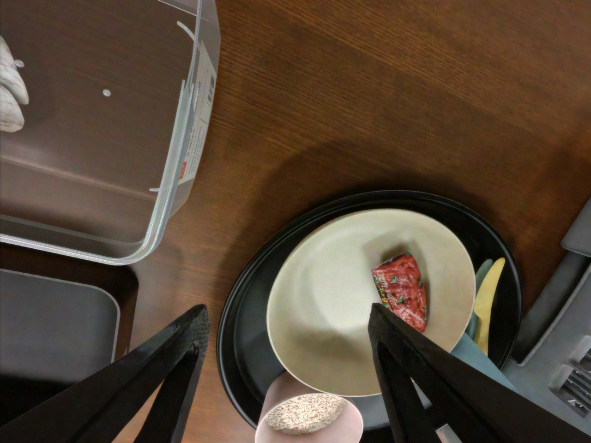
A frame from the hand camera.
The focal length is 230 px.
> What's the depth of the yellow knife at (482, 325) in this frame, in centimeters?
Roughly 27.8 cm.
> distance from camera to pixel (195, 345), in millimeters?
I'd estimate 81 mm.
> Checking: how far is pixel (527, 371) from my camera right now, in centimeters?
Somewhere near 27.2 cm.
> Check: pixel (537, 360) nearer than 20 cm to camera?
no
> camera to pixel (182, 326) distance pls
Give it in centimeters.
Depth: 7.2 cm.
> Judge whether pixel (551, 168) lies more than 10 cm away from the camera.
yes
